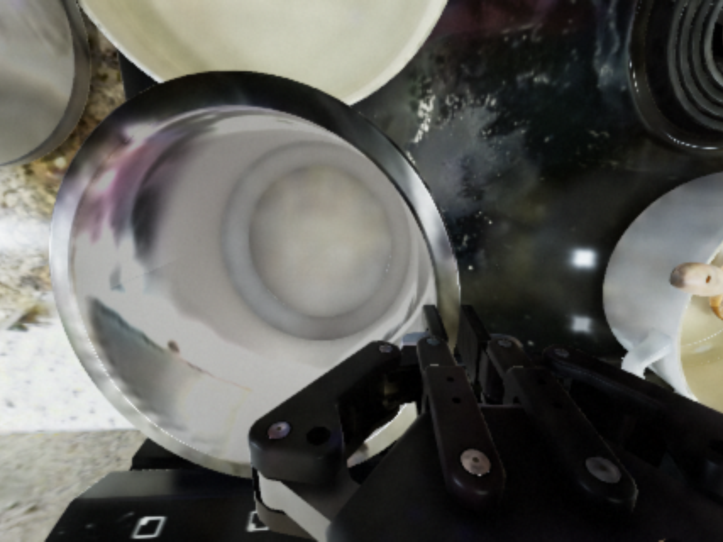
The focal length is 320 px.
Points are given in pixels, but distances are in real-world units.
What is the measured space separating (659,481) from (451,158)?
30.5 cm

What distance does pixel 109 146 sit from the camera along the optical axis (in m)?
0.140

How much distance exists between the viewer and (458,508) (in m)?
0.062

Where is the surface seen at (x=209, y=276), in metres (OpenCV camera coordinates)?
(-0.131, 0.005, 0.288)

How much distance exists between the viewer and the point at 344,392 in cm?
9.4

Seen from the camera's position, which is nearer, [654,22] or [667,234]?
[667,234]

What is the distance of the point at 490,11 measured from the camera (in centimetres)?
28.7

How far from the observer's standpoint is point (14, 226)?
387mm

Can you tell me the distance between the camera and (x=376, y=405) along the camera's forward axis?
11.7 cm

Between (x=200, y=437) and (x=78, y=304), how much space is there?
0.329 feet

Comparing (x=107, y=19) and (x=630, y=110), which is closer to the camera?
(x=107, y=19)

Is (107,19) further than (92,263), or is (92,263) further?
(107,19)

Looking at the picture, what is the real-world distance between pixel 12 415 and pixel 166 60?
513mm

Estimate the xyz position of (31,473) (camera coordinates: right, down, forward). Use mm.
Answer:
(-392, 241, 409)

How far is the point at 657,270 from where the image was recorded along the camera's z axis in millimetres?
276

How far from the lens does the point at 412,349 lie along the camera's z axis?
0.125 m

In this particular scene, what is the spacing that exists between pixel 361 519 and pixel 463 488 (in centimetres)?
2.0

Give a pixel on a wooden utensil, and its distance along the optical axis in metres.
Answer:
(718,285), 0.210 metres
